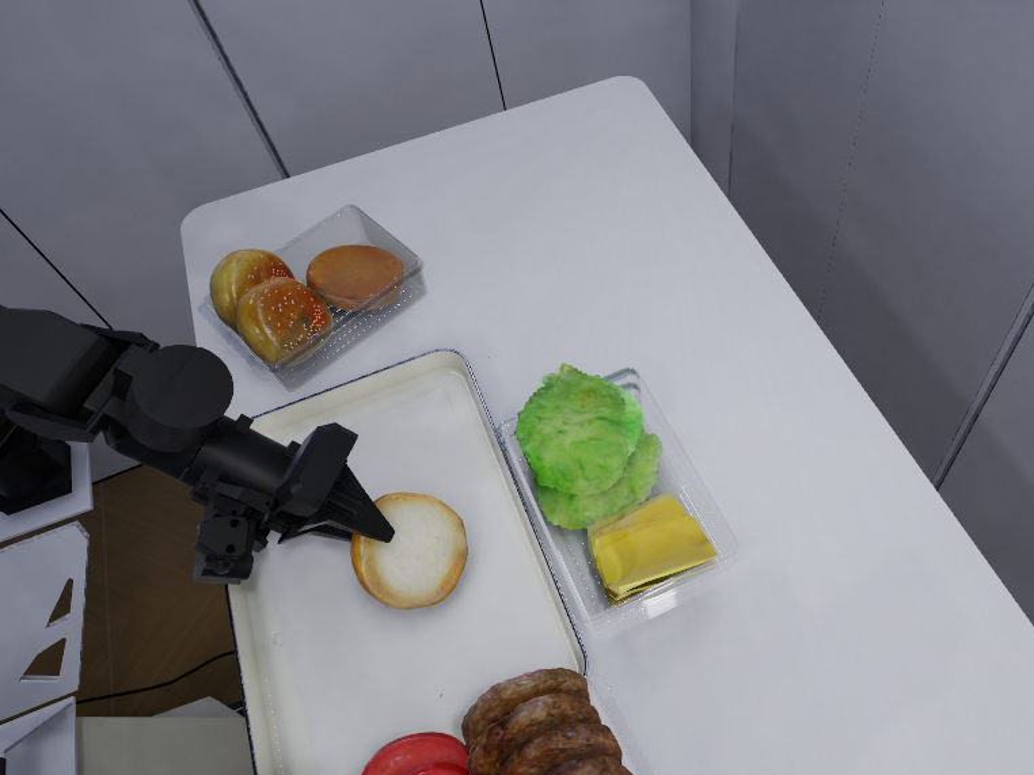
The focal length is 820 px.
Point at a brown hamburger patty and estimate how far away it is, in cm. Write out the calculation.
Location: (569, 711)
Opposite edges: (466, 763), (586, 700)
Apparent span = √((586 - 466)² + (763 - 700)²) = 136 px
Physical span ≈ 9.0 cm
Distance from the camera = focal length · physical span / apparent span = 820 · 9.0 / 136 = 54.3 cm
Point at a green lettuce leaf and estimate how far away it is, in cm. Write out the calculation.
Location: (566, 456)
Opposite edges: (538, 473), (620, 392)
Apparent span = √((620 - 538)² + (473 - 392)²) = 115 px
Physical span ≈ 10.0 cm
Distance from the camera = focal length · physical span / apparent span = 820 · 10.0 / 115 = 71.3 cm
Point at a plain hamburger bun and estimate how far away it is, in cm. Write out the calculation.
Location: (398, 577)
Opposite edges: (382, 603), (435, 498)
Apparent span = √((435 - 382)² + (603 - 498)²) = 118 px
Physical span ≈ 9.5 cm
Distance from the camera = focal length · physical span / apparent span = 820 · 9.5 / 118 = 66.0 cm
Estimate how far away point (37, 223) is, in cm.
128.3
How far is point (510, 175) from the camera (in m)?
0.99
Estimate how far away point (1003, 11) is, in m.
0.78
